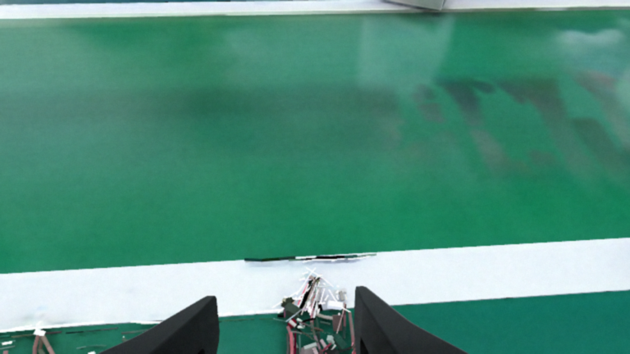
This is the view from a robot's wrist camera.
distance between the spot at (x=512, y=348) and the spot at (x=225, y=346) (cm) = 16.9
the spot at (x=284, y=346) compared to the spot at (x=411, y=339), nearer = spot at (x=411, y=339)
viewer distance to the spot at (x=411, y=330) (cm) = 7.5
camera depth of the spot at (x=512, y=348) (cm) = 24.1
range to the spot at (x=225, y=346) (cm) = 24.1
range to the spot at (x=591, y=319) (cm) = 25.5
